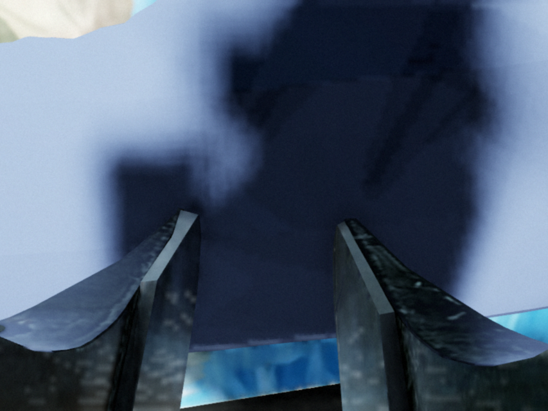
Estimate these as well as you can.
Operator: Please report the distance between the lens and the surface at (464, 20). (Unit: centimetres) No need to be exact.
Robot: 13 cm
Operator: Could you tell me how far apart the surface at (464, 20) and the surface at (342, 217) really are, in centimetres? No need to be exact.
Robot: 5 cm
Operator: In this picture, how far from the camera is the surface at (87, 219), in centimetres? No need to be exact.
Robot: 15 cm
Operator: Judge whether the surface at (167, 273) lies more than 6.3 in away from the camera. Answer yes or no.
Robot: No
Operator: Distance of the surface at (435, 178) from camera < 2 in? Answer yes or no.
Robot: No
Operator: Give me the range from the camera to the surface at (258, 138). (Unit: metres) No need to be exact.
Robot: 0.14 m
